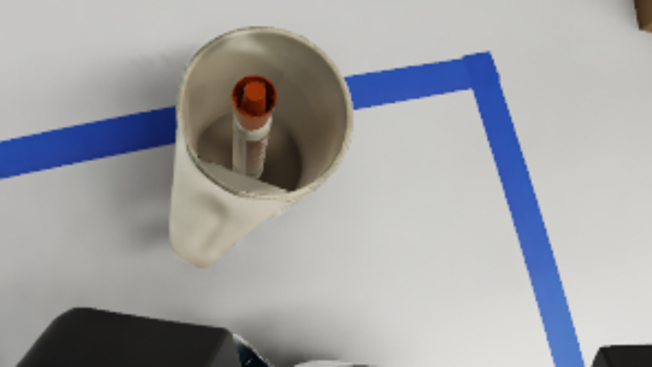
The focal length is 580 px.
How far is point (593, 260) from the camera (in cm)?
39.3
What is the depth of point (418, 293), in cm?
34.8
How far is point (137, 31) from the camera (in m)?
0.339
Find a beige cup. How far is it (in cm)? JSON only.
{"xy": [290, 64], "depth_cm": 28.1}
